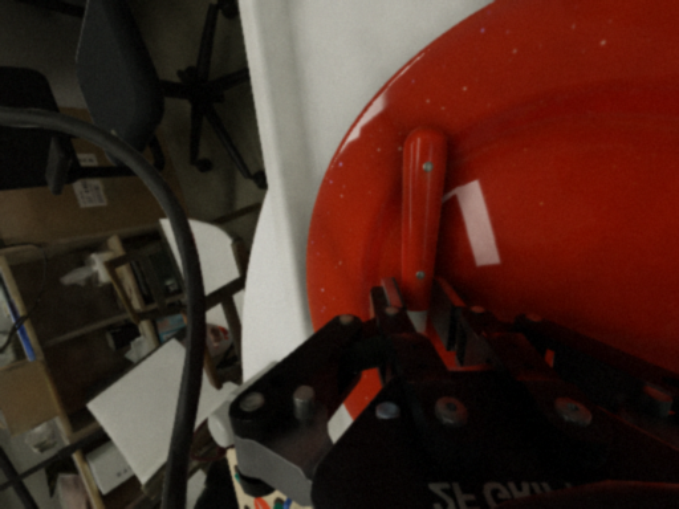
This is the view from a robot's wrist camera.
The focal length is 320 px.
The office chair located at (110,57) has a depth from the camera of 90.4 cm.
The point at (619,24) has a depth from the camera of 9.4 cm.
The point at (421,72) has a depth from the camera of 12.9 cm.
